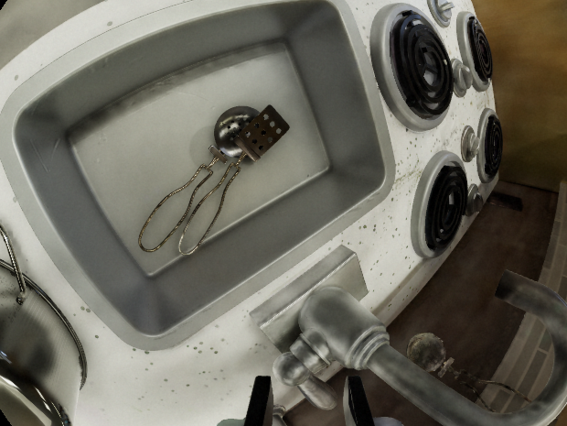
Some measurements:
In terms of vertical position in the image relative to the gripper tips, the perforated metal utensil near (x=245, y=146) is further up.
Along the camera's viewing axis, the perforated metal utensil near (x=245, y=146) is 19.1 centimetres out.
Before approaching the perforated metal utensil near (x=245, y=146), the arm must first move 4.9 centimetres to the left and 12.0 centimetres up.
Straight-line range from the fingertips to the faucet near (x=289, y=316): 6.6 centimetres.
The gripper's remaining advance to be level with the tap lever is 3.2 centimetres.
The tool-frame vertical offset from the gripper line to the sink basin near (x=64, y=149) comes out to 12.3 centimetres up.
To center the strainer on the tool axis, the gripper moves 6.7 centimetres to the left and 12.7 centimetres up.
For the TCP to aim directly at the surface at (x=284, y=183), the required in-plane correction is 2.0 centimetres to the left and 8.8 centimetres up.
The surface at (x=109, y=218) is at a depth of 15.5 centimetres.
